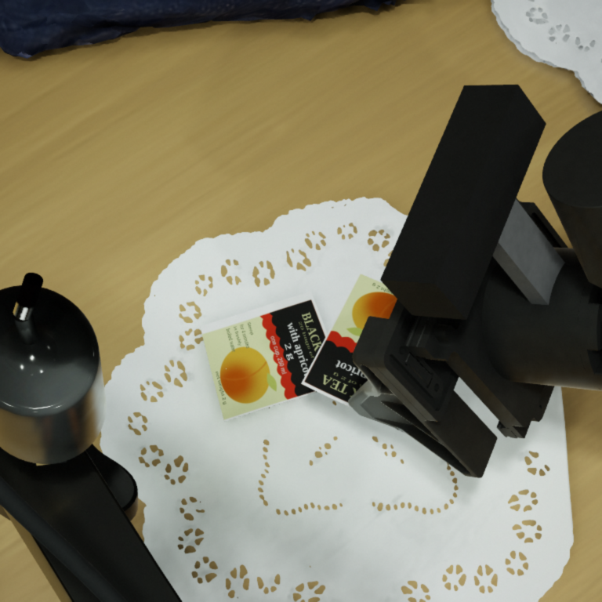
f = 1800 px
1. The tea packet @ (244, 373): less than 2 meters from camera?
(A) Yes (B) No
A
2. Of the spot at pixel (469, 204) and the spot at pixel (449, 103), which lies nearer to the camera?
(A) the spot at pixel (449, 103) (B) the spot at pixel (469, 204)
B
3. Quick check: how far is the spot at pixel (469, 204) from the spot at pixel (449, 103)?
(A) 0.120 meters (B) 0.540 meters (C) 0.327 meters (D) 0.198 meters
C
4. Estimate the camera's range to the spot at pixel (43, 153).
(A) 0.249 meters (B) 0.488 meters (C) 0.955 meters (D) 1.871 meters
C
5. Say how far the spot at pixel (343, 455) is from the tea packet @ (244, 373).
(A) 0.178 meters (B) 0.065 meters (C) 0.107 meters (D) 0.039 meters
B
6. The spot at pixel (43, 153) is how far from the spot at pixel (524, 563)?
(A) 0.095 meters (B) 0.176 meters (C) 0.051 meters (D) 0.329 meters
D
